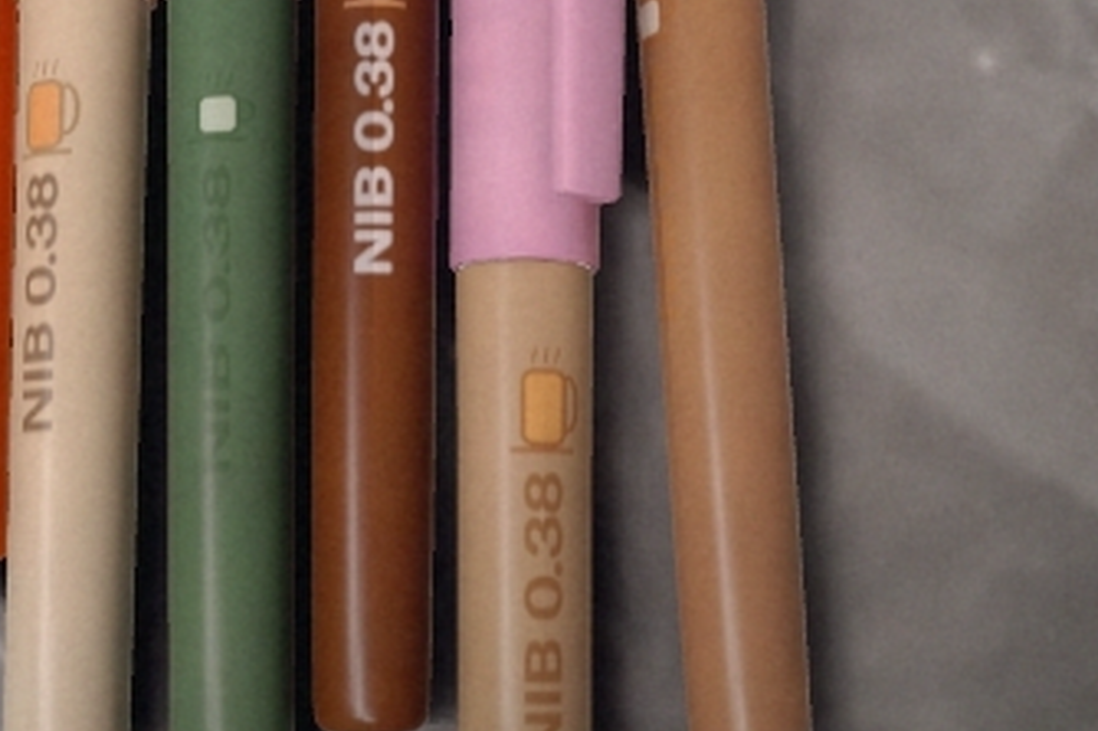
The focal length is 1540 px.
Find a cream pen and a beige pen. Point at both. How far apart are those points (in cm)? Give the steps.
Cream pen: pixel (60, 73), depth ≈ 13.8 cm
Beige pen: pixel (516, 706), depth ≈ 12.4 cm
Gap across the image ≈ 6.6 cm
Depth gap = 13.8 − 12.4 = 1.4 cm
Distance = √(gap across the image² + depth gap²) = √(6.6² + 1.4²) = 6.7 cm
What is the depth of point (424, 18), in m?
0.141
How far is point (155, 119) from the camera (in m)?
0.150
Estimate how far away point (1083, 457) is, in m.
0.136
